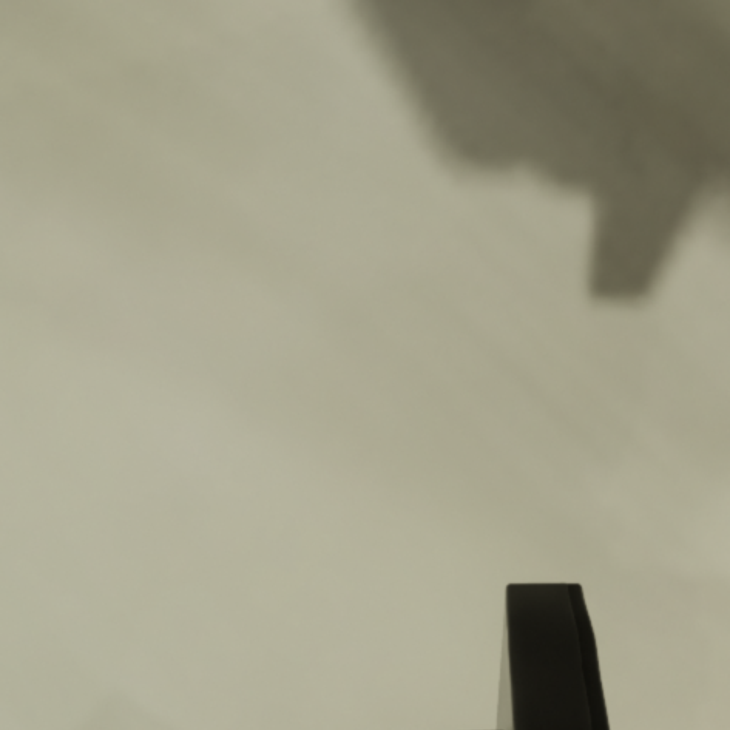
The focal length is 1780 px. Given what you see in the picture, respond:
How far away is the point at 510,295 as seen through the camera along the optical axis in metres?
0.229

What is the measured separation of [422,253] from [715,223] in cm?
3.7

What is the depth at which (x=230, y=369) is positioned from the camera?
0.240 meters

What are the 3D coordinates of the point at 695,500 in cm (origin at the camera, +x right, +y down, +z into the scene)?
(4.4, 1.8, 23.8)

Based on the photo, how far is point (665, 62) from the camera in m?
0.213

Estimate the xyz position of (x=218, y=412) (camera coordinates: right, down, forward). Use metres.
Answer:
(-0.020, 0.007, 0.243)

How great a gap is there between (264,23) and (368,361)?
46 mm

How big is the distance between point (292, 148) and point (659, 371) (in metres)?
0.055

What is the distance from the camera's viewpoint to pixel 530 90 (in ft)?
0.712

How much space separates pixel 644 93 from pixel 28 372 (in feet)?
0.301

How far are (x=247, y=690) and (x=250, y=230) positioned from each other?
7.3 centimetres

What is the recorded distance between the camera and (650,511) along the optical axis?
0.240m

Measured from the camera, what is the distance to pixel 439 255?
0.228 m

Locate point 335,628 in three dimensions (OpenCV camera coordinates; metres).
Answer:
(-0.004, 0.038, 0.255)

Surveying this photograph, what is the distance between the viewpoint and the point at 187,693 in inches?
10.42

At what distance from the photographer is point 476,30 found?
215 millimetres

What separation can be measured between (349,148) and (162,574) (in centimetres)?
7.1

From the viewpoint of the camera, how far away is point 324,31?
8.59 inches
